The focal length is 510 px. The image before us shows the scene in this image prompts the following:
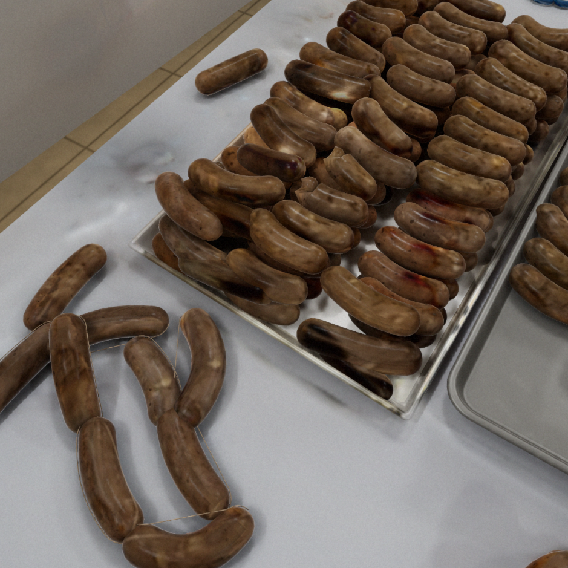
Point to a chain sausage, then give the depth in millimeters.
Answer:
(205, 330), 508 millimeters

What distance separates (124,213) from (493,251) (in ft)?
1.46

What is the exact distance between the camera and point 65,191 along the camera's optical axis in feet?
2.15

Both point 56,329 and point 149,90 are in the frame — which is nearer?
point 56,329

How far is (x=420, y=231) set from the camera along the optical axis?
1.764 ft

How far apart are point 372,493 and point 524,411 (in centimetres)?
16.9

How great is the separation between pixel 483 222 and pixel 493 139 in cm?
10.1

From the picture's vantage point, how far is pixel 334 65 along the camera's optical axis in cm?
63.3

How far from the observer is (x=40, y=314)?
525 millimetres

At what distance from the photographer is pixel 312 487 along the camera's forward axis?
456 mm

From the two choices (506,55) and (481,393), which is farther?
(506,55)

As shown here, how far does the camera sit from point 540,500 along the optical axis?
443 mm

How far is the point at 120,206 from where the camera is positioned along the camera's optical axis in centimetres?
64.0

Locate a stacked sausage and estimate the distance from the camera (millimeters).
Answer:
[466, 195], 541 millimeters

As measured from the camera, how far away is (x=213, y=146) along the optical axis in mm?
690

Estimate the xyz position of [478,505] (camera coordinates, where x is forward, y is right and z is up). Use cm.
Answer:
(44.2, 17.2, -19.6)

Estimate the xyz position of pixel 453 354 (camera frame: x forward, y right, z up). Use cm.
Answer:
(51.9, 17.5, -7.3)

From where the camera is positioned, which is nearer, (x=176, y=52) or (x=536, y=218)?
(x=536, y=218)

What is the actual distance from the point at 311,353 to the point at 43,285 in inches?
11.61
